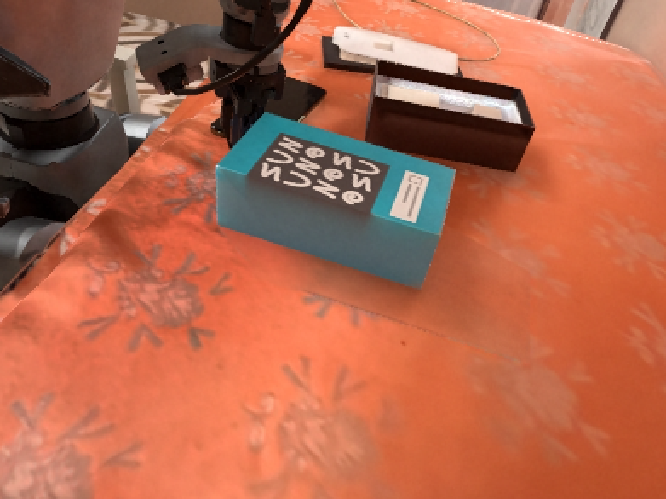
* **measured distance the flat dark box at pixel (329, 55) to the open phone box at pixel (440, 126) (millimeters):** 248
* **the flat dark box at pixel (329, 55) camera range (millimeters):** 722
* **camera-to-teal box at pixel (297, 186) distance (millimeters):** 406
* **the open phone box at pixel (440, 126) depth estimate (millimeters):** 557
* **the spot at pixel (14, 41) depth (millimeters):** 413
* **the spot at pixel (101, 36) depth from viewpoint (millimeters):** 502
